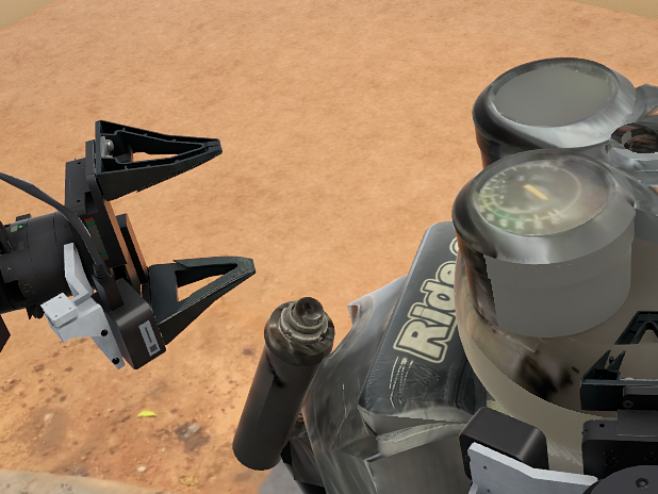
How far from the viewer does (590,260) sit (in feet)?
1.827

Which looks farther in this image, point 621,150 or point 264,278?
point 264,278

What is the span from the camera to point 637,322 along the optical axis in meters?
0.589

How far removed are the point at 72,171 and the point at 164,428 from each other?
1513mm

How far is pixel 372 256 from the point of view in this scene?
241.9 centimetres

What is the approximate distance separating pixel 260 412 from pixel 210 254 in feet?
5.247

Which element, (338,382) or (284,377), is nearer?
(338,382)

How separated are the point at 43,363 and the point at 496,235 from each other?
1928 millimetres

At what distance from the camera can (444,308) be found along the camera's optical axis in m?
0.790

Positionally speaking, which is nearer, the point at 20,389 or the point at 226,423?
the point at 226,423

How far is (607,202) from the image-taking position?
0.568m

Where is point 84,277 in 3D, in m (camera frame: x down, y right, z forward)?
(0.019, -0.155, 0.659)

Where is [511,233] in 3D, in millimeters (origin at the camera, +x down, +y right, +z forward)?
(-7, 98, 564)

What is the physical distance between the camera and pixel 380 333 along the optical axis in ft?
2.713

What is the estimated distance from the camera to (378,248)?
2436 mm

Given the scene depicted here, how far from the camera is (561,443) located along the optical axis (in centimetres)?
59.2

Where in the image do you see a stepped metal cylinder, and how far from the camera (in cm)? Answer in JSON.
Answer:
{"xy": [291, 326], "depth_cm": 87.8}

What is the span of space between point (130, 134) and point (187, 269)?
0.115 m
